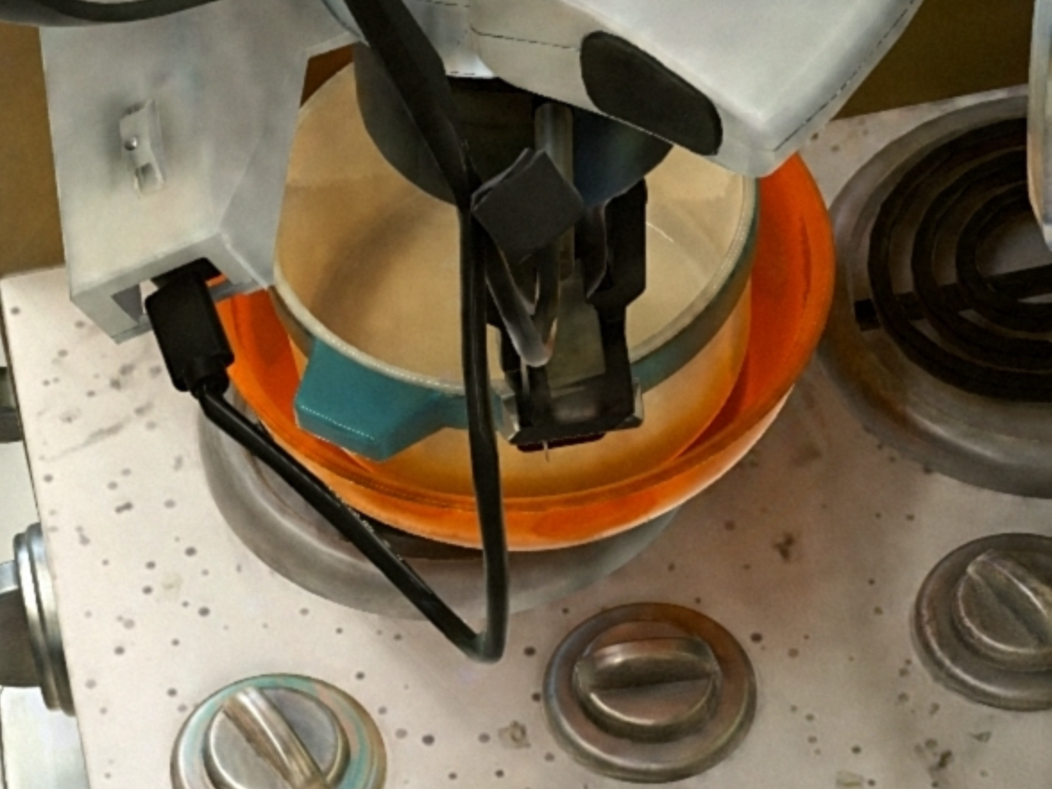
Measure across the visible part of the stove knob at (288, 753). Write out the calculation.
Physical size ≈ 3.7 cm
Edge pixels: (204, 740), (350, 764)
Size in pixels = √((350 − 204)² + (764 − 740)²) = 148 px
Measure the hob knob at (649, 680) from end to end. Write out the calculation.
Physical size ≈ 3.7 cm
Edge pixels: (572, 680), (722, 680)
Size in pixels = 722 − 572 = 150 px
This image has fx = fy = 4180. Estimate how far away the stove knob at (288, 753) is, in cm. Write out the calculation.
Depth = focal length × physical size / size in pixels = 4180 × 3.7 / 148 = 104.5 cm
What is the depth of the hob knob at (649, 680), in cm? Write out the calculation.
Depth = focal length × physical size / size in pixels = 4180 × 3.7 / 150 = 103.1 cm
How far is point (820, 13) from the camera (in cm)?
81.1
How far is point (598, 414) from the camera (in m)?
0.907
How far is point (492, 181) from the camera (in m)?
0.712
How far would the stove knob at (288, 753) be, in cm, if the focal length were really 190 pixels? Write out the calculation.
Depth = focal length × physical size / size in pixels = 190 × 3.7 / 148 = 4.8 cm
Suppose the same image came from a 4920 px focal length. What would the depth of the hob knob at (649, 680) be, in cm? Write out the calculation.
Depth = focal length × physical size / size in pixels = 4920 × 3.7 / 150 = 121.4 cm
